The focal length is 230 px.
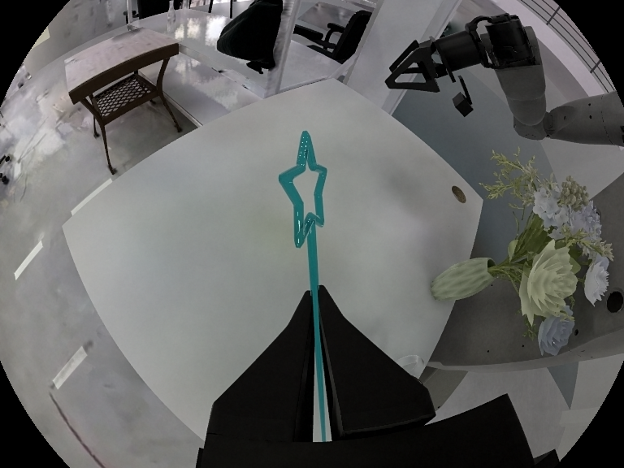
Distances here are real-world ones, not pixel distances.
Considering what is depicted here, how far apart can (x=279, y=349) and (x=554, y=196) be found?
201 mm

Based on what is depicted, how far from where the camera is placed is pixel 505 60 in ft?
0.60

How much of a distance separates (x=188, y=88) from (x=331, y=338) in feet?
6.41

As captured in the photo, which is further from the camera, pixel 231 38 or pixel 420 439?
pixel 231 38

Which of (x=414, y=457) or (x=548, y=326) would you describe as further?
(x=548, y=326)

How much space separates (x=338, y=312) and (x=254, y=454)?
5.5cm

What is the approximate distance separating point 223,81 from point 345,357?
2002 mm

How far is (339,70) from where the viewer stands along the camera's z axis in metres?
0.90

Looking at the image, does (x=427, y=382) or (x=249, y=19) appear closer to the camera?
(x=249, y=19)

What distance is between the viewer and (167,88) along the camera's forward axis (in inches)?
50.97

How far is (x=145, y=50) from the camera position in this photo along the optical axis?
67.5 centimetres

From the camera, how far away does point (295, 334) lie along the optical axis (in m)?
0.07

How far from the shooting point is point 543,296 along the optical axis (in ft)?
0.33

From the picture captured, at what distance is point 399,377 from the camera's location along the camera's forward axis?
0.04m

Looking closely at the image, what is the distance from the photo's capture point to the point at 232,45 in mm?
519

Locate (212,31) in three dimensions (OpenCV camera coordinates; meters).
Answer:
(-0.622, -1.266, 0.960)

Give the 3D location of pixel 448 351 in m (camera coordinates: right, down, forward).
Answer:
(0.294, 0.252, 0.393)
